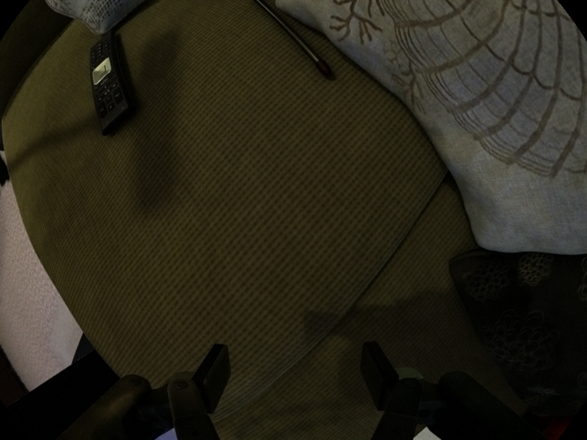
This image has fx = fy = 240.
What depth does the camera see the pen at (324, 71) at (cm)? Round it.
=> 20cm.
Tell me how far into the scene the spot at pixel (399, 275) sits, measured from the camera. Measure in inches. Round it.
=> 9in.
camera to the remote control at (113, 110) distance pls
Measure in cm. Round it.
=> 20cm.
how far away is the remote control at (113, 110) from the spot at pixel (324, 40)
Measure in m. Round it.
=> 0.26m.
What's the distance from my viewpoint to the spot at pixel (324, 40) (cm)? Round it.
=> 21cm.
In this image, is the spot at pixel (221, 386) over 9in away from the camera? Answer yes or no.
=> No.
